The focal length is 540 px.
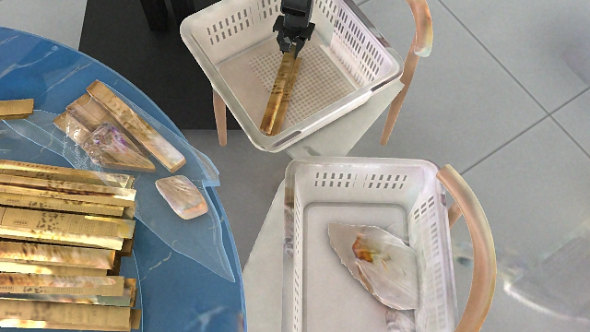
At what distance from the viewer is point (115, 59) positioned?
1.757 m

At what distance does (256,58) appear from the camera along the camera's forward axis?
1.549 metres

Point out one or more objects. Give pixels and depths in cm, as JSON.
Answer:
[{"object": "chopstick sleeve", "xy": [272, 108], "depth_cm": 141.4}]

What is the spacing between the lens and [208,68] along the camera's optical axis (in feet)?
4.356

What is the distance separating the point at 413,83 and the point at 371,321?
42.17 inches

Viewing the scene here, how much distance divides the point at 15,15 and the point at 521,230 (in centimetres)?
206.5

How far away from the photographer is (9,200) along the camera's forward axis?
3.143 feet

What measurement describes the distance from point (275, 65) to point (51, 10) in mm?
1140

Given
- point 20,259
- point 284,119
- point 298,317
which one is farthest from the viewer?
point 284,119

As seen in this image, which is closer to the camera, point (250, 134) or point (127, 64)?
point (250, 134)

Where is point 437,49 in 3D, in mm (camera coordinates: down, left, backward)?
(-458, -559, -2111)

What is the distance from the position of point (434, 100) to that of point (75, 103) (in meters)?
1.342

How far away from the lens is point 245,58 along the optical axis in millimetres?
1548

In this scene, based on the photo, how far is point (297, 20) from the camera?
4.445ft

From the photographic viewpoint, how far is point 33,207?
956 millimetres

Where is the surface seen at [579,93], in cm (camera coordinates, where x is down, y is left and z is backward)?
(-27.5, -108.2, -204.6)

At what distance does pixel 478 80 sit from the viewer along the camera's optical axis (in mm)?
2058

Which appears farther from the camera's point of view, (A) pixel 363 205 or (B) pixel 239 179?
(B) pixel 239 179
